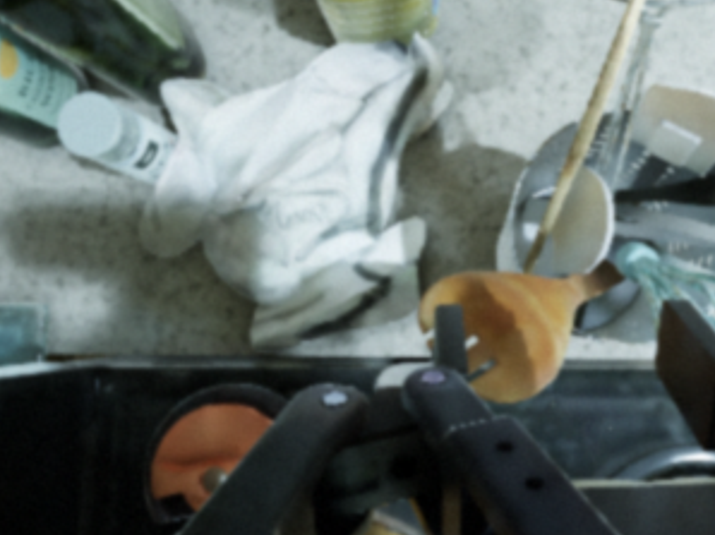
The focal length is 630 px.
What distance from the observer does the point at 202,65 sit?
52.7 centimetres

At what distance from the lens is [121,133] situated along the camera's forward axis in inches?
17.35

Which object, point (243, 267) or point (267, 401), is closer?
point (267, 401)

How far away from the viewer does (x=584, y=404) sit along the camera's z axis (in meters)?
0.42

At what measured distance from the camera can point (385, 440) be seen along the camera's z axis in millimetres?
114

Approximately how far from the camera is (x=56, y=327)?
0.55 m

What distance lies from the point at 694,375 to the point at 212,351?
0.43 metres

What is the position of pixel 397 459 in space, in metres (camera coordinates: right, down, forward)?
(0.008, 0.035, 0.116)

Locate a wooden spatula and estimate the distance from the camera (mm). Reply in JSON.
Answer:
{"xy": [603, 80], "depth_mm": 208}

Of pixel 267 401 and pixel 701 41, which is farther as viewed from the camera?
pixel 701 41

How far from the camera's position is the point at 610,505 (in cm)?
8.7

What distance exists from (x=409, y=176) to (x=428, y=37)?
11.1cm

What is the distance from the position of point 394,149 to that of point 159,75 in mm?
179

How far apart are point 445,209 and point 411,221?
3.1cm

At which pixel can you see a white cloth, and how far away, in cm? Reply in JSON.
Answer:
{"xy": [322, 178], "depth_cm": 46.2}

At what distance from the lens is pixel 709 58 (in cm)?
46.3

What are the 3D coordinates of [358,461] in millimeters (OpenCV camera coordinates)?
(1, 34, 115)

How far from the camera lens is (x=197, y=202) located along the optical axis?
0.49 m
